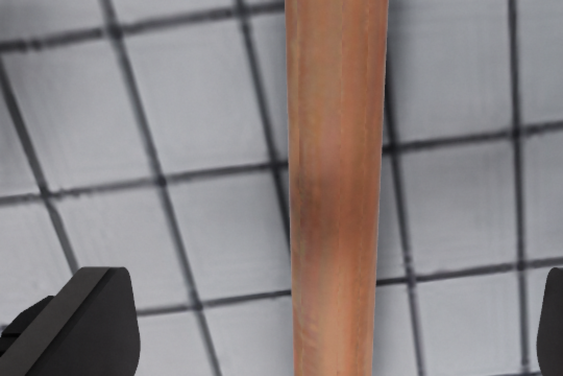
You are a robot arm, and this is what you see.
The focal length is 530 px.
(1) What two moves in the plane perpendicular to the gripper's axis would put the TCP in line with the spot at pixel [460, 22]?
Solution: 36 millimetres to the right, then 45 millimetres up
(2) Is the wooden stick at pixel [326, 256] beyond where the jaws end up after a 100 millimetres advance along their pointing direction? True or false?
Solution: false
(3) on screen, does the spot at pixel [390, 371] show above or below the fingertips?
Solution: below
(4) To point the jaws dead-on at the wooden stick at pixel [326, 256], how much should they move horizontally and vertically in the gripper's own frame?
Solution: 3 millimetres to the left, then 18 millimetres down
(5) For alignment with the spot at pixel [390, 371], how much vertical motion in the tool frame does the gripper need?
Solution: 82 millimetres down
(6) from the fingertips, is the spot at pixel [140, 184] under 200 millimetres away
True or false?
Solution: true
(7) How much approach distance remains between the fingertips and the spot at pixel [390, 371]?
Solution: 79 millimetres
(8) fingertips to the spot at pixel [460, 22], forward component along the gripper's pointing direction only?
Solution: 77 millimetres
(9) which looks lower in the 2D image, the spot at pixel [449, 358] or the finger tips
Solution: the spot at pixel [449, 358]
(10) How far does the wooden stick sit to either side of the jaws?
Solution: 3 millimetres to the left
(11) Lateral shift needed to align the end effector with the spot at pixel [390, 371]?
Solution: 21 millimetres to the right
